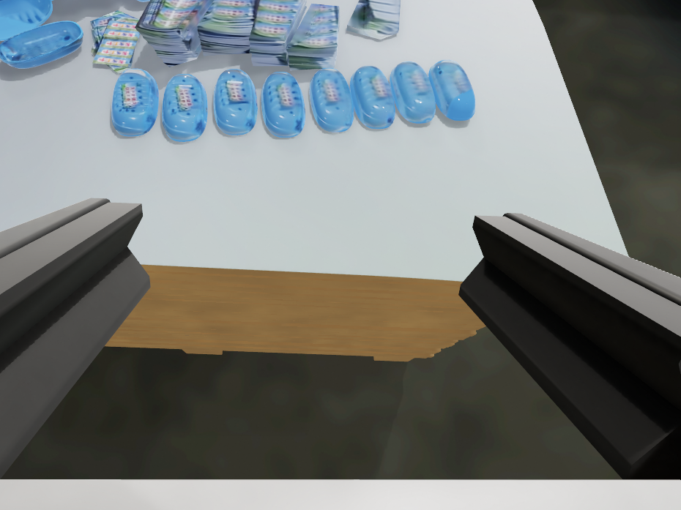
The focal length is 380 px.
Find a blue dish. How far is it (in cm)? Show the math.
Location: (283, 121)
Edges: (261, 104), (304, 104)
Apparent size = 304 - 261 = 43 px
True size ≈ 5.9 cm
Distance from the camera = focal length × true size / apparent size = 380 × 5.9 / 43 = 52.1 cm
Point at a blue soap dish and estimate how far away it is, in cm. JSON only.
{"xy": [31, 46], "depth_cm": 55.3}
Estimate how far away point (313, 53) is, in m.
0.549
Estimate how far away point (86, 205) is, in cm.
8.2
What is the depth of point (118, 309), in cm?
7.9
